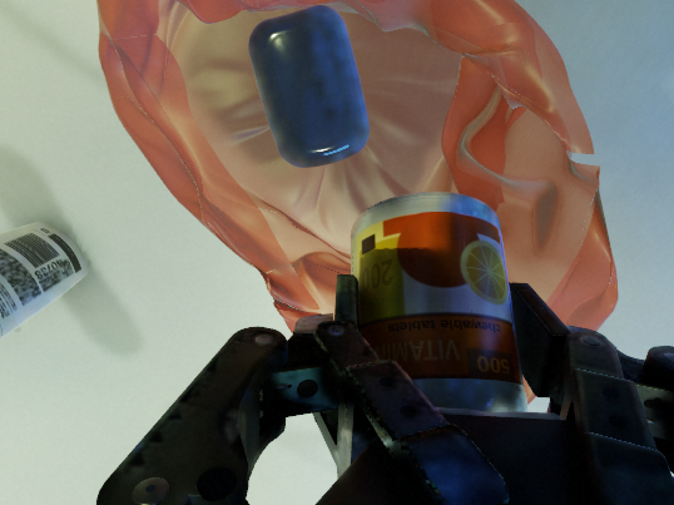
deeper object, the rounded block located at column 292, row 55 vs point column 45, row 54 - point column 45, row 54
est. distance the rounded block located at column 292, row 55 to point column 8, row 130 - 203 mm
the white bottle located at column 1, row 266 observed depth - 233 mm
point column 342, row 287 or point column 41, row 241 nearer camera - point column 342, row 287
